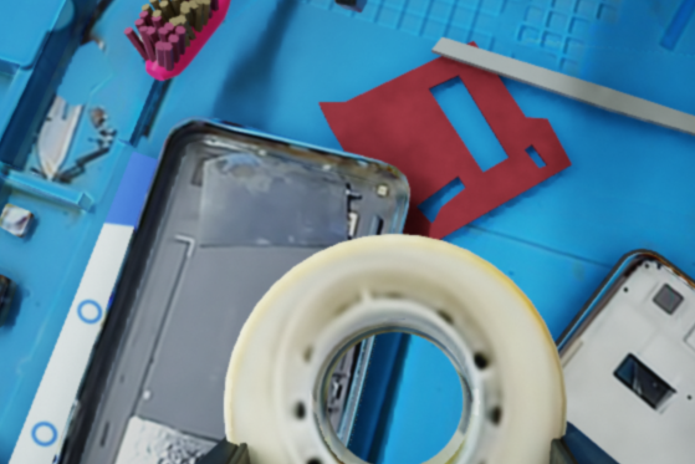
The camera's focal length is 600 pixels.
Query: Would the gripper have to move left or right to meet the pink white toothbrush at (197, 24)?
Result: Left
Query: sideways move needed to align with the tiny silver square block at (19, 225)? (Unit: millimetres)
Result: 114 millimetres to the left
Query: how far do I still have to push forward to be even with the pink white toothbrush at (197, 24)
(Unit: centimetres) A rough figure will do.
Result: 12 centimetres
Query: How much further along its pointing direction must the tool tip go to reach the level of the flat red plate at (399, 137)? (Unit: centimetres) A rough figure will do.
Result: 12 centimetres
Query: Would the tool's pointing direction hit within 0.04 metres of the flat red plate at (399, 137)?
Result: Yes
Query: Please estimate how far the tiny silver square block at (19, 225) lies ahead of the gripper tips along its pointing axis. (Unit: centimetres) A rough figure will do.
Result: 10 centimetres
